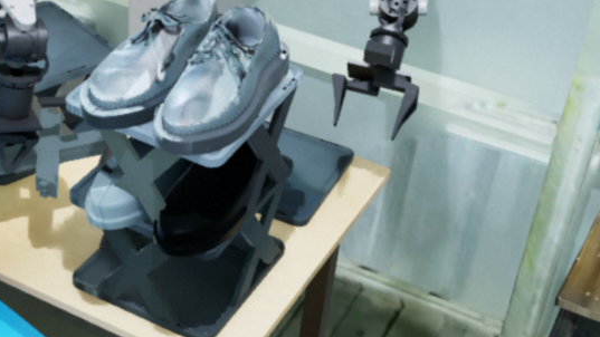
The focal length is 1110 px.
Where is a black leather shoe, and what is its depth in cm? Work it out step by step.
Location: (199, 100)
Edge pixels: (188, 63), (260, 112)
Apparent size = √((260 - 188)² + (112 - 63)²) = 87 px
Actual size ≈ 11.7 cm
Depth = focal length · actual size / apparent size = 1110 · 11.7 / 87 = 149.3 cm
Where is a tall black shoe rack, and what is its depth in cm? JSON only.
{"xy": [217, 289], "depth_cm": 171.2}
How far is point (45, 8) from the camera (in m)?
2.06
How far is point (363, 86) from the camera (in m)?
1.77
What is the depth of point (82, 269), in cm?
172.4
